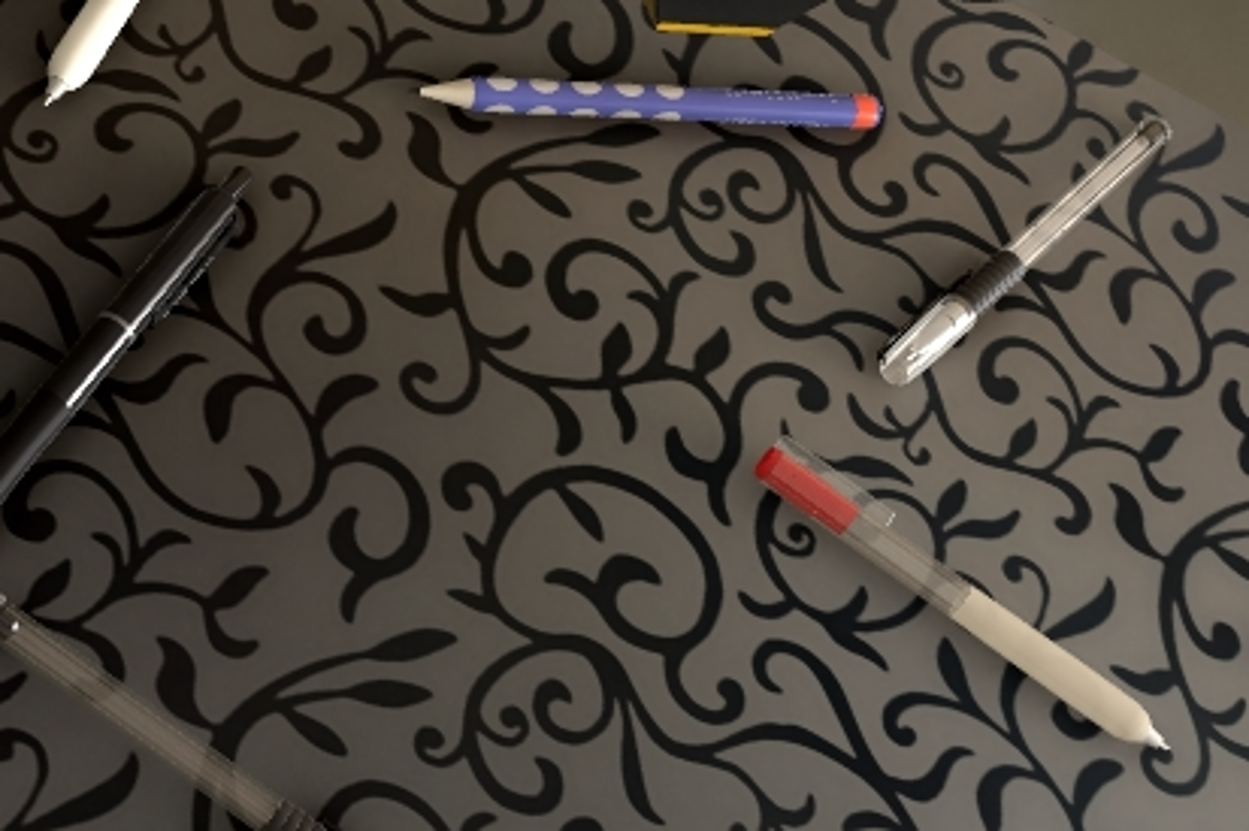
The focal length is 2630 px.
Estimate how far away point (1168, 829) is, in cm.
74.3
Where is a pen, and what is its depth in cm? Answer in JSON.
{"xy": [1120, 714], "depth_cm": 74.2}
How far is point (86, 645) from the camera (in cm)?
65.9
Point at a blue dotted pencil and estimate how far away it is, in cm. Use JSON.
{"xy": [742, 110], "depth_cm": 79.8}
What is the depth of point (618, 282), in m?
0.76
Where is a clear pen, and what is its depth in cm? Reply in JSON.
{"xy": [948, 315], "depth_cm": 78.5}
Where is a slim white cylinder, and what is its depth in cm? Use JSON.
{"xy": [86, 49], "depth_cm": 72.5}
